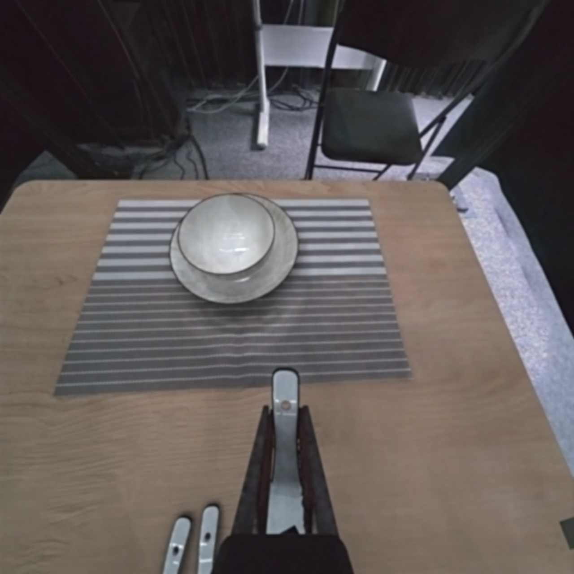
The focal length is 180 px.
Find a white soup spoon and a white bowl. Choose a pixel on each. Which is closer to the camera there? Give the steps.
White soup spoon: at (181, 541), depth ≈ 17.6 cm
White bowl: at (228, 243), depth ≈ 27.5 cm
Depths: 17.6 < 27.5
Closer to the camera: white soup spoon
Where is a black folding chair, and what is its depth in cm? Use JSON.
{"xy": [402, 30], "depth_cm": 39.1}
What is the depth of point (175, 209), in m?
0.315
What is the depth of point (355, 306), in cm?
26.8
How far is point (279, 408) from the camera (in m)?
0.108
